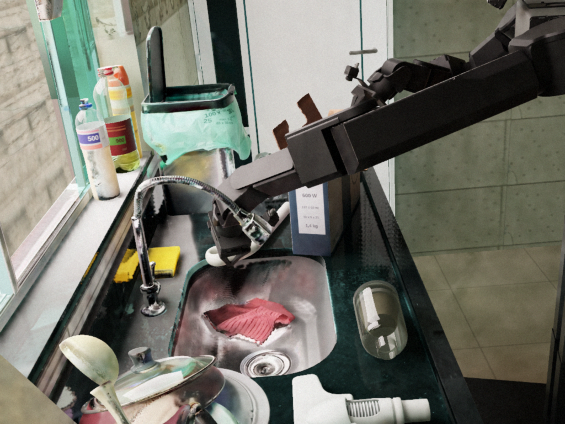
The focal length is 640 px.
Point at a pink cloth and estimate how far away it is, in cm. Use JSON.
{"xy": [251, 324], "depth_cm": 141.9}
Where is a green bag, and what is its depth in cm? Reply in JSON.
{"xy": [217, 125], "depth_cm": 157.5}
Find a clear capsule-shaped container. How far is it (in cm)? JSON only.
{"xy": [388, 317], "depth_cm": 104.5}
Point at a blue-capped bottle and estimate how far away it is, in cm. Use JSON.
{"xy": [99, 178], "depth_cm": 141.5}
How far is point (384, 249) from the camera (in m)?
1.424
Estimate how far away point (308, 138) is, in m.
1.096
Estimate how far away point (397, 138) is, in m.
1.045
